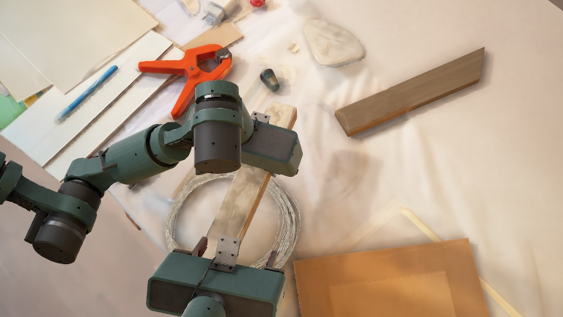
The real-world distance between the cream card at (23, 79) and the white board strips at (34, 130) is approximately 11 cm.
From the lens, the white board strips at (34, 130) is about 140 cm away.
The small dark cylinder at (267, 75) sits 144 cm from the camera.
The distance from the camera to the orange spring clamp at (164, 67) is 144 cm.
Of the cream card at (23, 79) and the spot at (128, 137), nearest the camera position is the spot at (128, 137).
